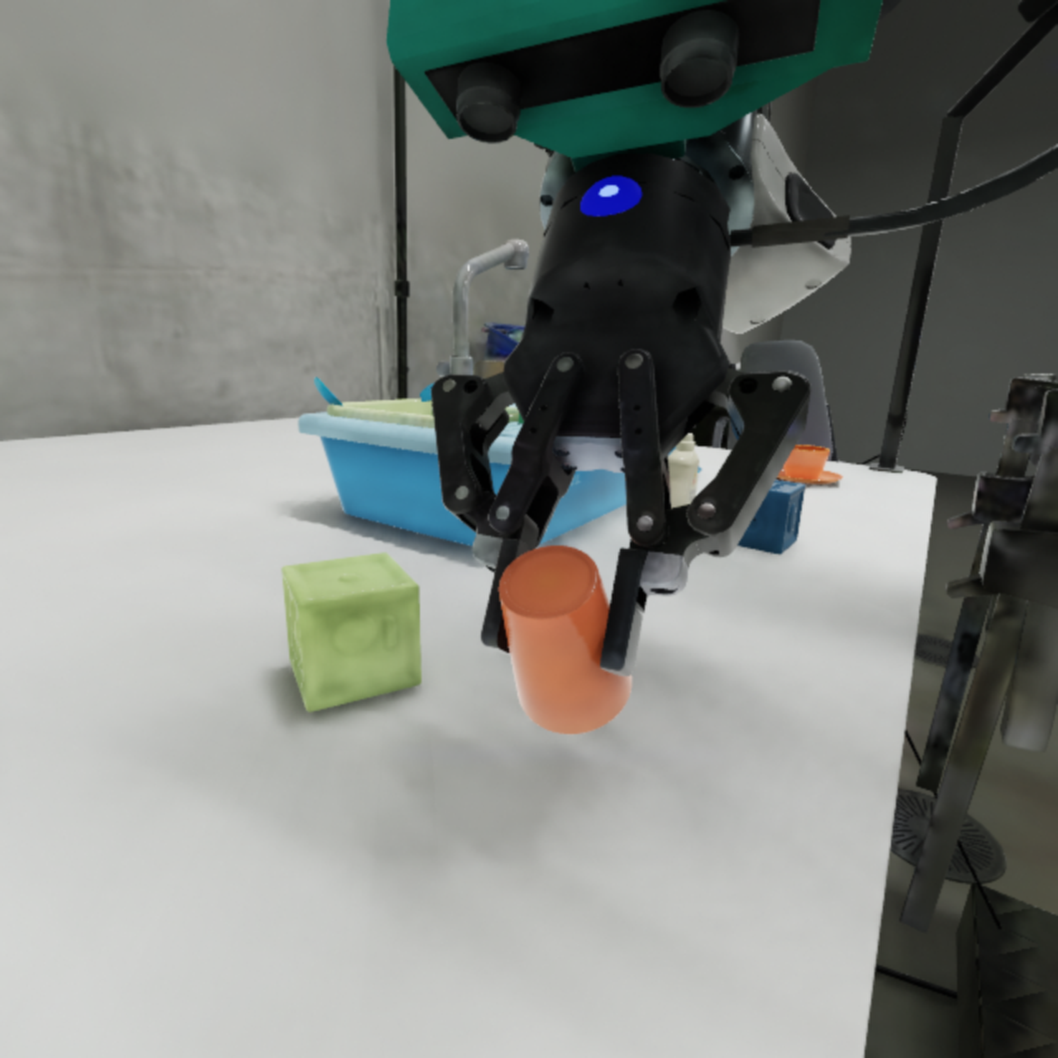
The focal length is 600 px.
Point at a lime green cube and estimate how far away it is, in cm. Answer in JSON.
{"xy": [366, 637], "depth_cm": 27.5}
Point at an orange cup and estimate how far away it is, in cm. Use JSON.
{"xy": [572, 609], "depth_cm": 16.9}
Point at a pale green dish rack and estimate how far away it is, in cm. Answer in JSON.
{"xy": [390, 414], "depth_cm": 52.0}
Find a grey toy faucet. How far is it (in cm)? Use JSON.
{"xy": [513, 252], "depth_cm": 72.0}
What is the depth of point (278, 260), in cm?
125.1
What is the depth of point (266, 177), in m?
1.199
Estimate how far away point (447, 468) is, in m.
0.218
